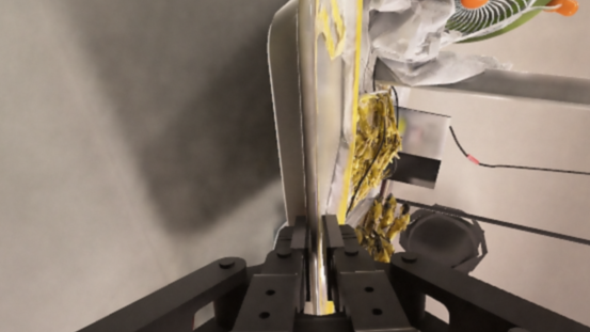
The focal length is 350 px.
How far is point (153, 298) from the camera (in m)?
0.09
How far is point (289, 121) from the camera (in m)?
0.14
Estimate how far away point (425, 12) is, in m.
0.45
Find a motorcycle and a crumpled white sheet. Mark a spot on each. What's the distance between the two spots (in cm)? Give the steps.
Motorcycle: pixel (378, 208), depth ~ 73.4 cm
Crumpled white sheet: pixel (400, 27), depth ~ 46.4 cm
Gap in the image plane ~ 26.2 cm
Depth gap = 73.4 - 46.4 = 27.0 cm
Distance = sqrt(gap in the image plane**2 + depth gap**2) = sqrt(26.2**2 + 27.0**2) = 37.6 cm
